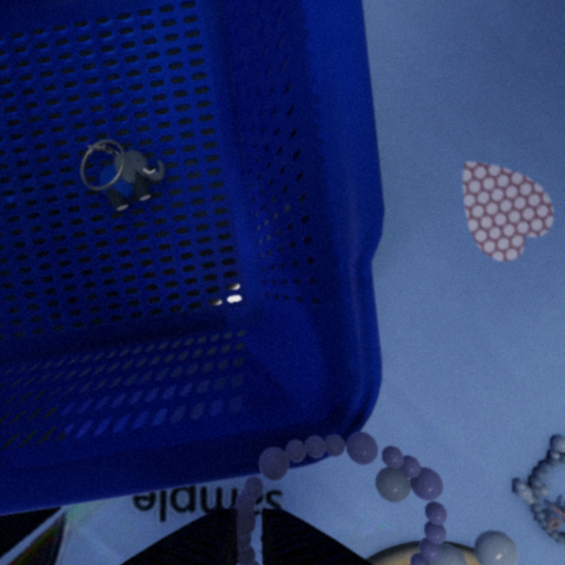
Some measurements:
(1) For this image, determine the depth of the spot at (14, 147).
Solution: Looks like 199 millimeters.
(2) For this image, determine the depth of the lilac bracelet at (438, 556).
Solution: Looks like 90 millimeters.
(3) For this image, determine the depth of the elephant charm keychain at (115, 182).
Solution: Looks like 191 millimeters.
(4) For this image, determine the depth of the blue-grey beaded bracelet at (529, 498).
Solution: Looks like 228 millimeters.
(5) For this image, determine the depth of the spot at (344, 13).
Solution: Looks like 105 millimeters.
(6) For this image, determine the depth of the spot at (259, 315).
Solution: Looks like 210 millimeters.
